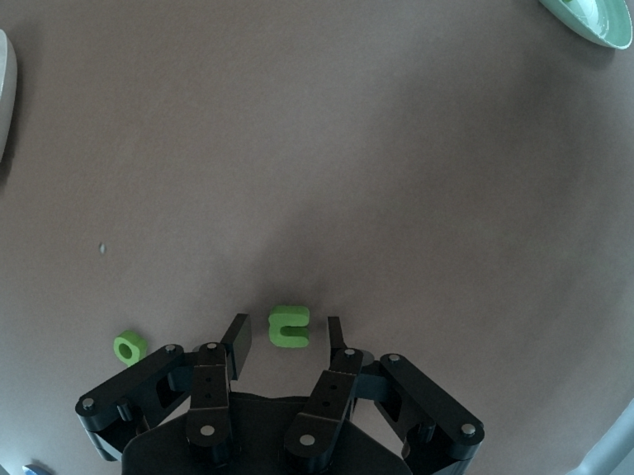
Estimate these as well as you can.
Determine whether pixel (185, 355) is positioned farther from the camera than the green letter located at (126, 340). (Y/N)
N

Work out how far pixel (475, 386) is from the camera's viewpoint.
17.7cm

At what distance from the camera does pixel (569, 432) appear?
20.3cm

How far are the green letter located at (126, 340) and pixel (77, 225) from each other?
9.0cm

